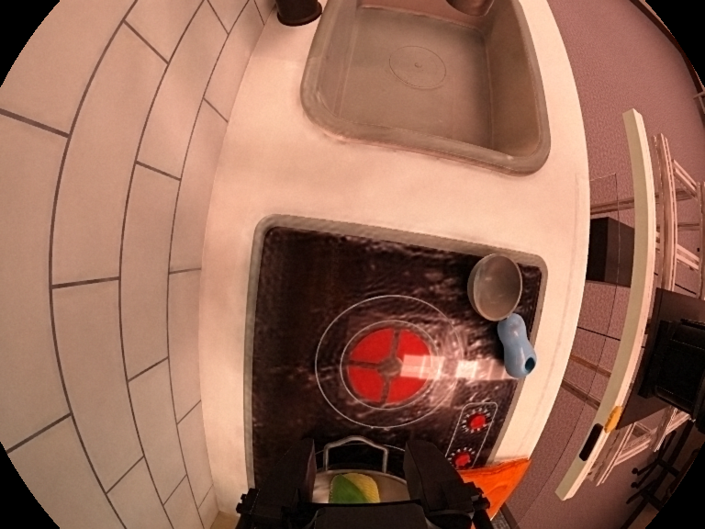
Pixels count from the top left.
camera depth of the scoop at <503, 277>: 14.7cm
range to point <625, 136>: 76.4cm
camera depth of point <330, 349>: 15.5cm
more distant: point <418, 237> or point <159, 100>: point <418, 237>
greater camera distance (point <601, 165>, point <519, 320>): point <601, 165>
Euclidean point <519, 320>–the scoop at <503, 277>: 2.8cm
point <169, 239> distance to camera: 12.0cm
